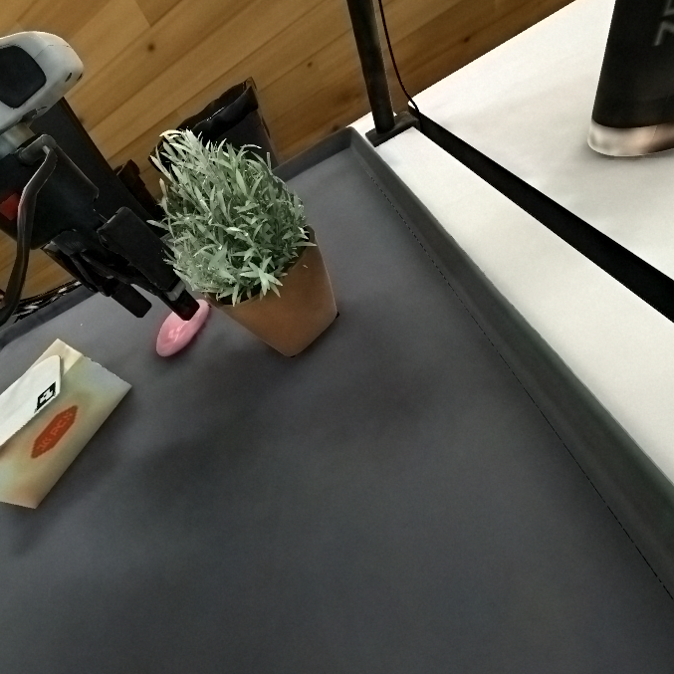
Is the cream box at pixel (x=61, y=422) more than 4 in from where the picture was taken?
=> yep
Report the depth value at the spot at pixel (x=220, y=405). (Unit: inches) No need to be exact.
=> 9 in
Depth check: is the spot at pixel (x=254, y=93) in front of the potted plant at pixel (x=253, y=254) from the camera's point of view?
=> nope
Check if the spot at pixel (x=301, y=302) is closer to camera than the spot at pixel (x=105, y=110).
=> yep
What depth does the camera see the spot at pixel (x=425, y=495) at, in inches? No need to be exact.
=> 6 in
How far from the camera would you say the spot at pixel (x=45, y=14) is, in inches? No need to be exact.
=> 48 in
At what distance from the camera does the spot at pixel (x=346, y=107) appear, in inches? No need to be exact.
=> 67 in
